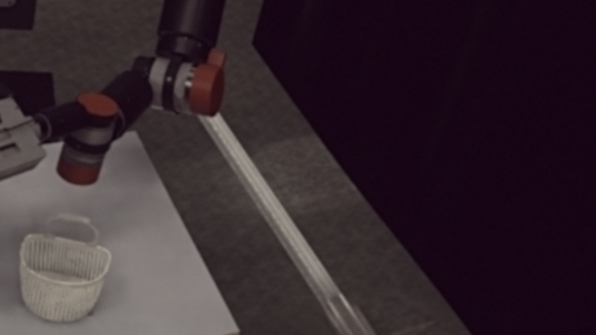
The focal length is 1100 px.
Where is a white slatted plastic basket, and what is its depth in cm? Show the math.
Location: (42, 278)
Opposite edges: (43, 318), (79, 215)
Size in pixels = sqrt((79 - 43)**2 + (318 - 215)**2) = 109 px
Real size ~ 17.2 cm
Distance = focal length * real size / size in pixels = 1100 * 17.2 / 109 = 173.6 cm
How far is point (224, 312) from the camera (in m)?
1.808
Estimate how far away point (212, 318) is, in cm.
179.2
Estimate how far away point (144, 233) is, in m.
1.919
